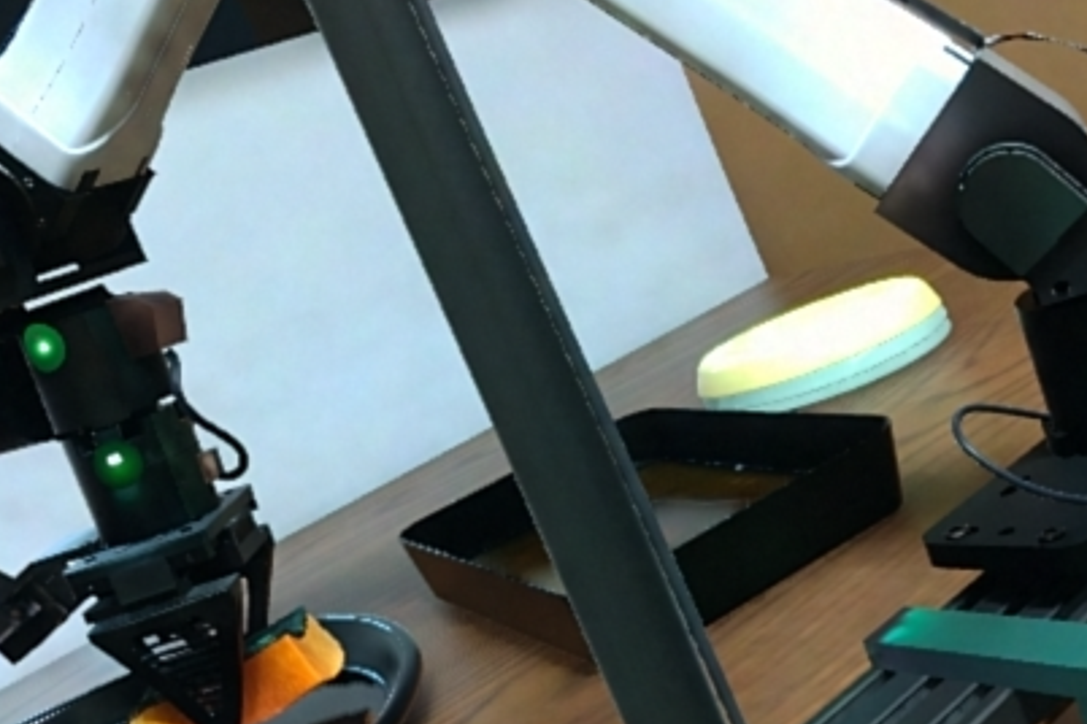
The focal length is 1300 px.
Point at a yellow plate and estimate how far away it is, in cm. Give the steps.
Location: (736, 368)
Edge pixels: (698, 383), (932, 289)
Size in pixels = √((932 - 698)² + (383 - 289)²) = 252 px
Real size ≈ 17.5 cm
Distance = focal length × real size / size in pixels = 1300 × 17.5 / 252 = 90.3 cm
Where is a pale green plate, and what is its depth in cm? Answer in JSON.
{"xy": [888, 352], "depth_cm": 85.6}
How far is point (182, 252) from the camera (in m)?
1.036
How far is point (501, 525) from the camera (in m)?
0.787
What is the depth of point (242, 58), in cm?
106.8
